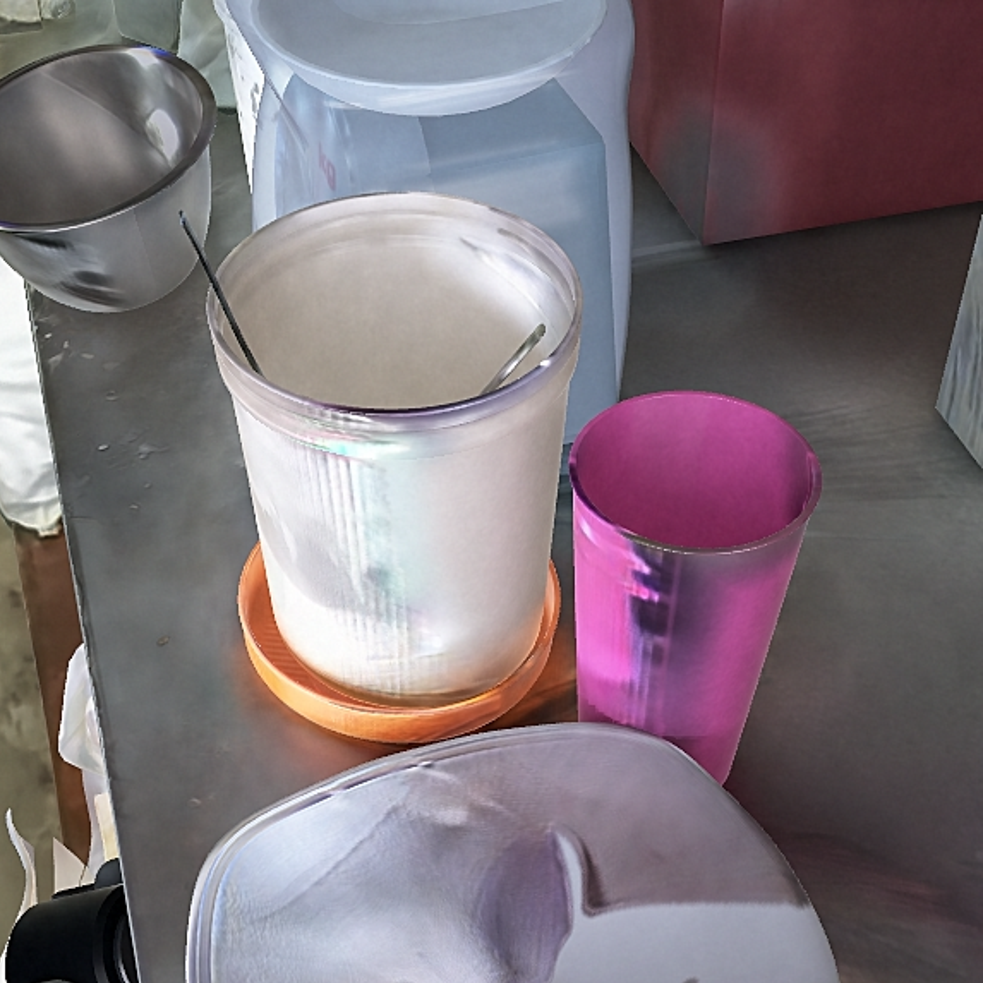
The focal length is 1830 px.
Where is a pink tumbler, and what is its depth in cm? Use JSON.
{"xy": [654, 647], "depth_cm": 62.1}
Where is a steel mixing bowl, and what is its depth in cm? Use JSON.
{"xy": [76, 139], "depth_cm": 99.6}
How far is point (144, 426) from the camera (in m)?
0.87
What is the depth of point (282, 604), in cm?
72.5
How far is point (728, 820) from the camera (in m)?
0.63
